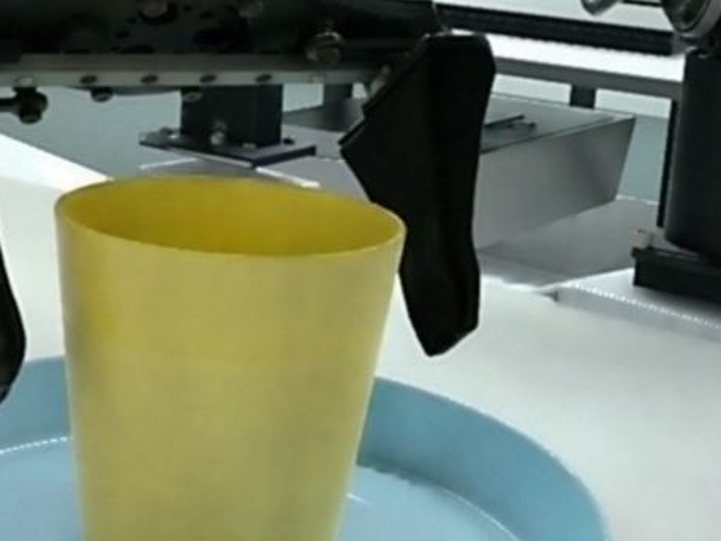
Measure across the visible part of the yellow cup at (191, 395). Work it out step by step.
Real size ≈ 6.4 cm
Edges: (68, 395), (369, 395)
Apparent size = 369 - 68 = 301 px
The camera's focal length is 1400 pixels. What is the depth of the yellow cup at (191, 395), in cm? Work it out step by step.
Depth = focal length · real size / apparent size = 1400 · 6.4 / 301 = 29.8 cm
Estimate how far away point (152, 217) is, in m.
0.34
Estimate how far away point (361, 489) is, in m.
0.37
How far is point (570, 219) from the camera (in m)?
1.07
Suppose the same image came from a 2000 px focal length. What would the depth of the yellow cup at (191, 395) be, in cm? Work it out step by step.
Depth = focal length · real size / apparent size = 2000 · 6.4 / 301 = 42.5 cm
